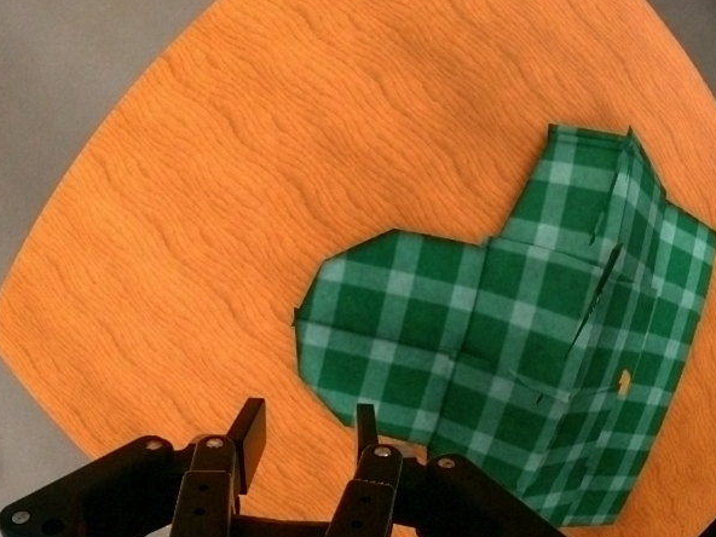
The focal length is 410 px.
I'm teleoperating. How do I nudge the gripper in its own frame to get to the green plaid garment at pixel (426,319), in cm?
right by 6.2 centimeters, then up by 2.6 centimeters, then forward by 8.6 centimeters
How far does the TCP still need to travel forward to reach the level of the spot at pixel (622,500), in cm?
8.4 centimeters
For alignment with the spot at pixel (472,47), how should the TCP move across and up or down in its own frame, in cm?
right by 9.3 centimeters, then up by 19.9 centimeters
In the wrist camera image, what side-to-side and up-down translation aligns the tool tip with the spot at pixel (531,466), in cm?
right by 13.2 centimeters, then down by 6.2 centimeters
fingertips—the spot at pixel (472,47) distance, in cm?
23.6 centimeters
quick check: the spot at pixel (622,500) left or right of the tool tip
right
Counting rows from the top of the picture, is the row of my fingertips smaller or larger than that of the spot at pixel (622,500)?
smaller
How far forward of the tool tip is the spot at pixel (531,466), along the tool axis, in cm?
5.5 centimeters
